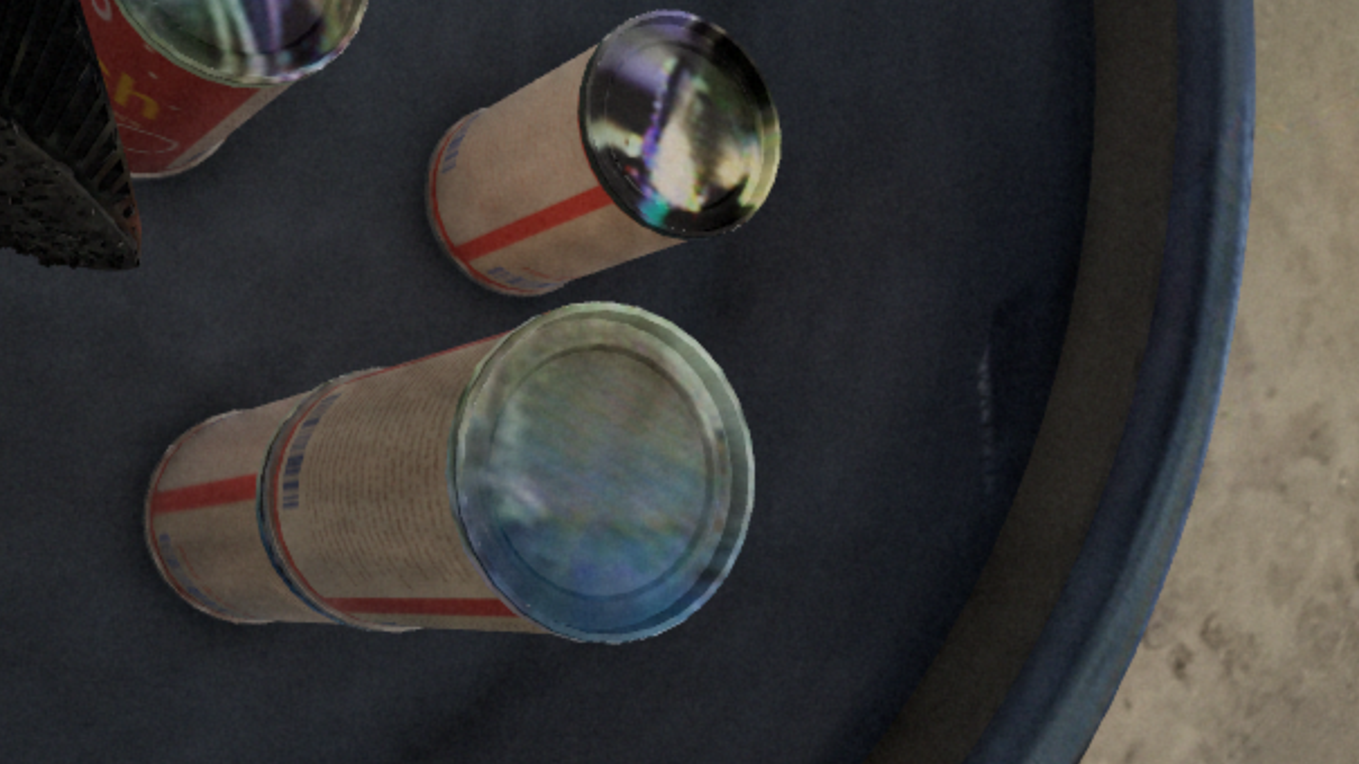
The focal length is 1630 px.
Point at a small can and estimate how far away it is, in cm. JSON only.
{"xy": [219, 479], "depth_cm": 32.9}
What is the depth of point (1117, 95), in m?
0.386
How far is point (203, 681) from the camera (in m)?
0.378
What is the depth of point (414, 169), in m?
0.417
